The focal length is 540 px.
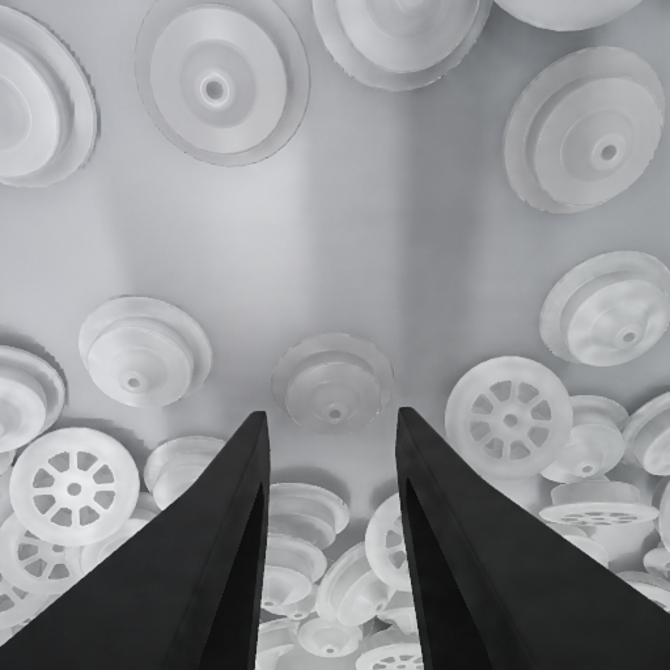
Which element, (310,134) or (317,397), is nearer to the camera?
(310,134)

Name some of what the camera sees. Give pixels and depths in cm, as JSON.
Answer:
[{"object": "loose wheel", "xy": [618, 300], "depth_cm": 10.8}, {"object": "white plastic wheel", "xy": [321, 381], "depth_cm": 11.6}, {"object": "single heaped wheel", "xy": [586, 508], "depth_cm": 13.2}]

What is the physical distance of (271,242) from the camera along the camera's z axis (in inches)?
4.18

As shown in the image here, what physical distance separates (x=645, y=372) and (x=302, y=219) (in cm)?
8.9

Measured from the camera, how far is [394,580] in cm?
14.2

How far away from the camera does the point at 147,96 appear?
89mm

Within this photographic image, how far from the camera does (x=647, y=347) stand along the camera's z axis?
11.5 cm

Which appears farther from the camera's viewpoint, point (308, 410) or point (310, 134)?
point (308, 410)

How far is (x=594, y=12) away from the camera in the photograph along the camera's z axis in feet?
0.234

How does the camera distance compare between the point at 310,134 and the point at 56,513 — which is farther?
the point at 56,513

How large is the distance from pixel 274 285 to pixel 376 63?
0.047 metres

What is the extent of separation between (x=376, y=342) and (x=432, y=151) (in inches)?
1.67

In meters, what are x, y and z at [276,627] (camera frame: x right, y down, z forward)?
(-0.018, 0.088, 0.163)

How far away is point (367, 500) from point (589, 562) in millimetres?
92

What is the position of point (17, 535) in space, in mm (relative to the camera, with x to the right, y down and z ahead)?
(-76, 48, 130)

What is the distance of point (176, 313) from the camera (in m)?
0.112

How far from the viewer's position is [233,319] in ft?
0.379

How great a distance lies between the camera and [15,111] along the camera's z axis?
0.272 ft
